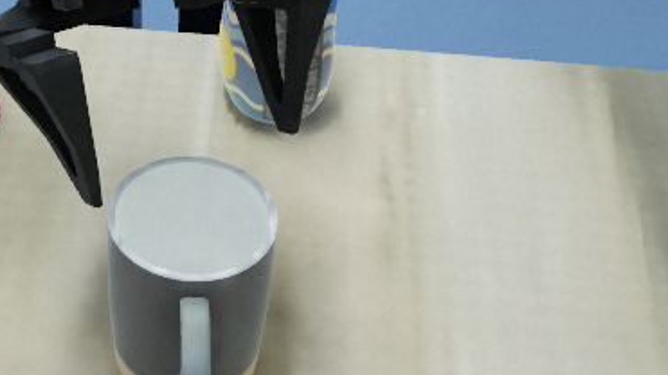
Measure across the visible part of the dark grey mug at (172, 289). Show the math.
Real size ≈ 7.7 cm
Edge pixels: (108, 289), (269, 289)
Apparent size = 269 - 108 = 161 px
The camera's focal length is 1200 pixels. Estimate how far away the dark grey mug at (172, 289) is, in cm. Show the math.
Depth = focal length * real size / apparent size = 1200 * 7.7 / 161 = 57.4 cm
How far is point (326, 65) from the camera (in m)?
0.736
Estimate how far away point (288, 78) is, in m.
0.545
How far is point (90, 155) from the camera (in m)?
0.501
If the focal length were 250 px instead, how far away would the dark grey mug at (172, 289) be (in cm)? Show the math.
Depth = focal length * real size / apparent size = 250 * 7.7 / 161 = 12.0 cm
